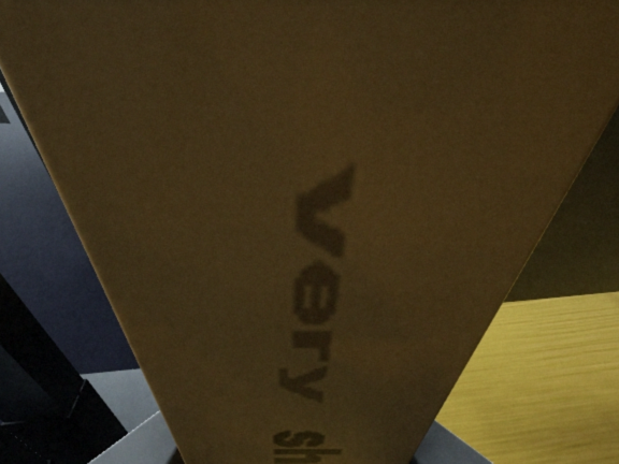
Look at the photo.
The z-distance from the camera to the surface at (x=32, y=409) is 0.360 metres.
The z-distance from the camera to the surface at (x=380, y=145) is 0.021 metres.
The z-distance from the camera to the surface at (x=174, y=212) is 0.024 metres.
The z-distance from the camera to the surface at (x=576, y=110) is 0.021 metres.
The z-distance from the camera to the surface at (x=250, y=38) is 0.017 metres.
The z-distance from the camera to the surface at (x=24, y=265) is 1.433 metres.
